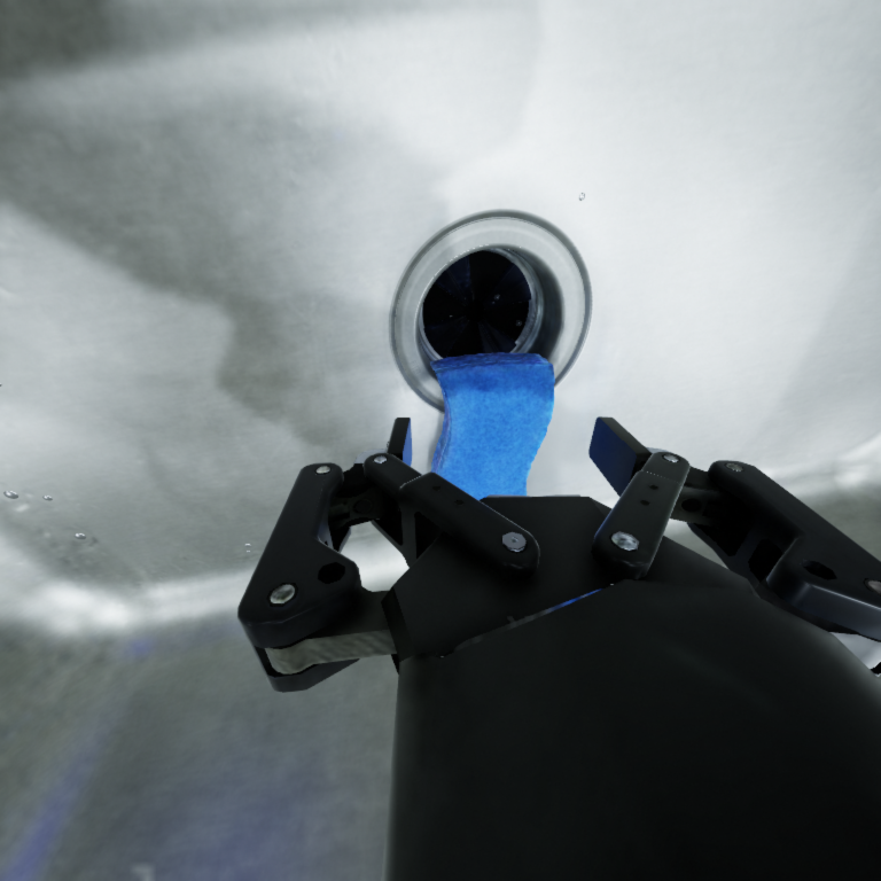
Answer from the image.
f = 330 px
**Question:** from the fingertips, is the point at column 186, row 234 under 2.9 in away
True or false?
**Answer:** False

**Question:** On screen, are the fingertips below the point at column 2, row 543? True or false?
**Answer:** False

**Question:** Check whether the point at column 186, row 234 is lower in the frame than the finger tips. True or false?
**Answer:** False

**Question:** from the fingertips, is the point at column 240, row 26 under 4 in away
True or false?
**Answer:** False

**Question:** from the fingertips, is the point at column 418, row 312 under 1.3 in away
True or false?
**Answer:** False

